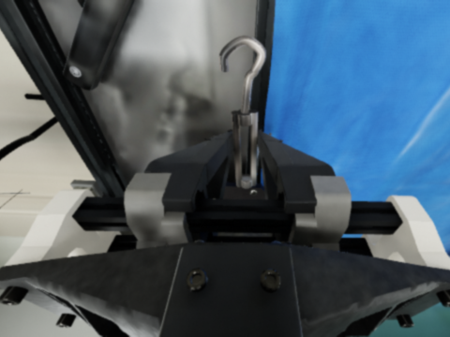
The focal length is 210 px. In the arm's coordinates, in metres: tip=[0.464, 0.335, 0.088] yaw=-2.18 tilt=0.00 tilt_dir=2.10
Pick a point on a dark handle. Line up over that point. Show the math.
Dark handle: at (86, 44)
Where the gripper would land: (247, 105)
Offset right in the image ≈ -0.112 m
Offset up in the image ≈ 0.051 m
Image right, in the arm's axes = (cos(yaw), sin(yaw)) = (cos(-2.18), sin(-2.18)) = (-0.572, -0.820)
Image up, in the arm's axes = (-sin(yaw), cos(yaw)) = (0.820, -0.572)
Move = offset right * image right + offset up * image up = -0.112 * (-0.572, -0.820) + 0.051 * (0.820, -0.572) = (0.106, 0.063) m
Goal = tip + move = (0.464, 0.335) + (0.106, 0.063) = (0.570, 0.398) m
Length of the move = sqrt(0.106^2 + 0.063^2) = 0.123 m
Lined up before the move (within 0.02 m)? 0.123 >= 0.02, so no
